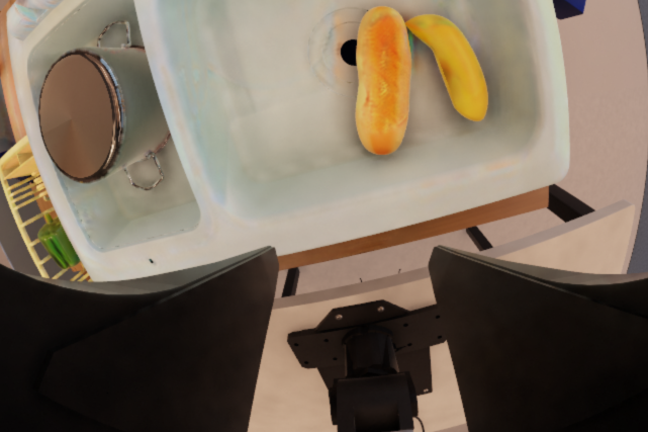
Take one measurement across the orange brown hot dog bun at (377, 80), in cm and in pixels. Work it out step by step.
Real size ≈ 3.3 cm
Edge pixels: (358, 80), (410, 80)
Apparent size = 410 - 358 = 52 px
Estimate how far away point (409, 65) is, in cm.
17.7
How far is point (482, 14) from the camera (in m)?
0.168
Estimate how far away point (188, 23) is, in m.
0.164
